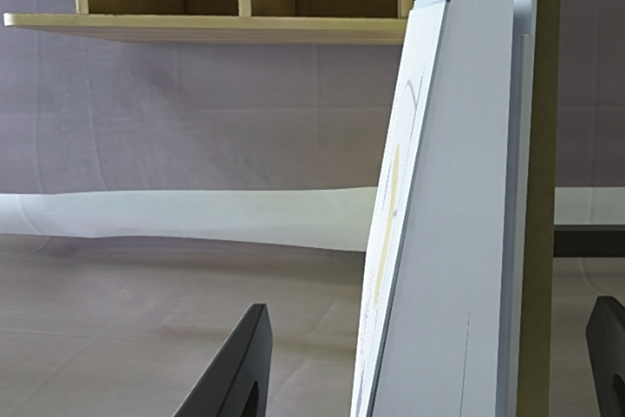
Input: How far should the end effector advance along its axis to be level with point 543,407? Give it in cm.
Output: 1.5 cm
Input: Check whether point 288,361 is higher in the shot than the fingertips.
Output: No
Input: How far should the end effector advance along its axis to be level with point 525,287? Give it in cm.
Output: 3.6 cm
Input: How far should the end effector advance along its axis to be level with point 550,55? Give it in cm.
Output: 7.4 cm
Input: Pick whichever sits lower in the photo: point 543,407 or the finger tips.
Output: Point 543,407
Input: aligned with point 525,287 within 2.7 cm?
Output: No
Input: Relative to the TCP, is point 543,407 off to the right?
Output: Yes
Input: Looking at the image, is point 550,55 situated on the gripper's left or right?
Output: Right
